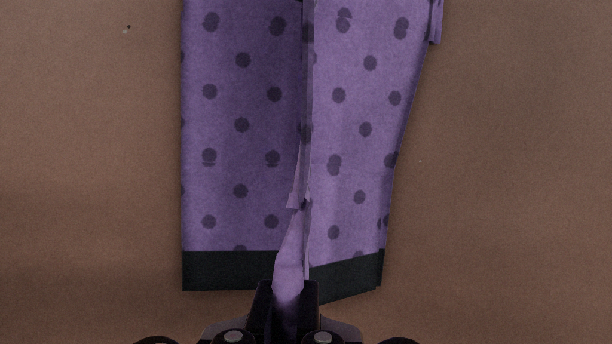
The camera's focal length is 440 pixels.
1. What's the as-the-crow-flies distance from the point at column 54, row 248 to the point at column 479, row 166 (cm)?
26.0 centimeters
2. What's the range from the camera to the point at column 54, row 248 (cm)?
25.4 centimeters
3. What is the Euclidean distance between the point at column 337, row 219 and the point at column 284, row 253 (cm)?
8.8 centimeters
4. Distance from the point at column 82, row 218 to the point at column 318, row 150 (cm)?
14.2 centimeters
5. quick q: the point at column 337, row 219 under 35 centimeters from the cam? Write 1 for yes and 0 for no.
1
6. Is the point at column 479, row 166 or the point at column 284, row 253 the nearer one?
The point at column 284, row 253
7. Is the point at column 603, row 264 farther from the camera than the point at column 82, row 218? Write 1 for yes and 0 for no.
1
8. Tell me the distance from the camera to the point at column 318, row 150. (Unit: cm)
23.5 centimeters
